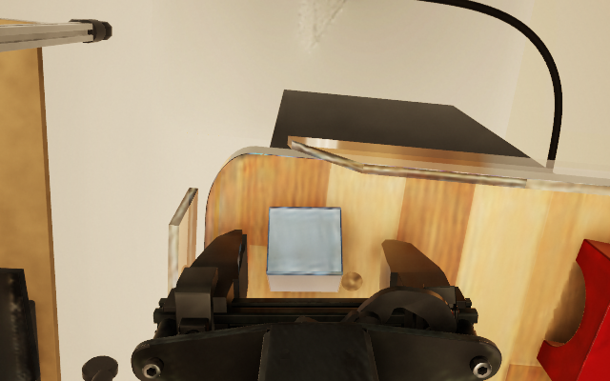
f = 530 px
[request] Pixel column 276, row 372 nearer to the lens than the blue block located at column 318, row 247?
[reply] yes
[request] Which is farther from the spot the photo was taken from, pixel column 376, row 299 or pixel column 539, row 315?
[reply] pixel column 539, row 315
[request] Pixel column 532, row 272 is how far from the camera in millimetres?
[reply] about 227 millimeters
[request] distance from camera to pixel column 409, row 376 in millimetres?
[reply] about 150 millimeters
[request] Give an estimate of the distance between pixel column 539, row 315 and the blue block located at column 318, row 247. Give it in millimetres.
[reply] about 106 millimeters
